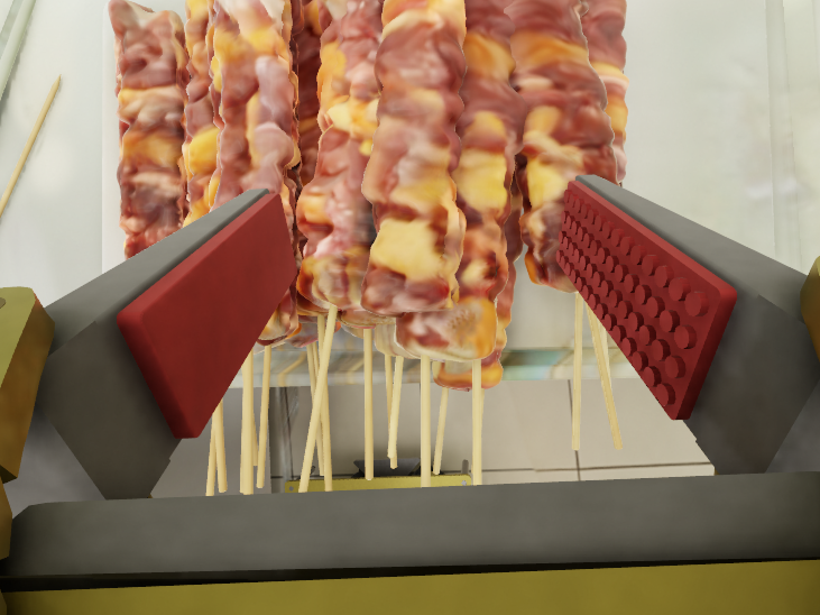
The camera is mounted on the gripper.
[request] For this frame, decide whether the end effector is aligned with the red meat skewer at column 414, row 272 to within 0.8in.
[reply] No.
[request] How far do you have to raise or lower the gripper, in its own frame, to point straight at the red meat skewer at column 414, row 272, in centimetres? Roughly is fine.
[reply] Down 4cm.
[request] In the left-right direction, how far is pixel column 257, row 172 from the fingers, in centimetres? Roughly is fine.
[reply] Left 8cm.
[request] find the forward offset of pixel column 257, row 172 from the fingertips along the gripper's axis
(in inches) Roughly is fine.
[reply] 4in.
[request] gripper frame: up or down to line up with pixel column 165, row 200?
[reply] Down.
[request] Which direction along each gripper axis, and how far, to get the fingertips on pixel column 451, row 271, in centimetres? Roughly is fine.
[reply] Right 1cm, down 5cm, forward 7cm.
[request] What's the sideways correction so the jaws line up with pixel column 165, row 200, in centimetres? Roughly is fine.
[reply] Left 18cm.
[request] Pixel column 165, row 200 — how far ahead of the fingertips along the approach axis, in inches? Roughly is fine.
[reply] 7in.
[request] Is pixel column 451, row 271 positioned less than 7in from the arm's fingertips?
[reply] Yes.
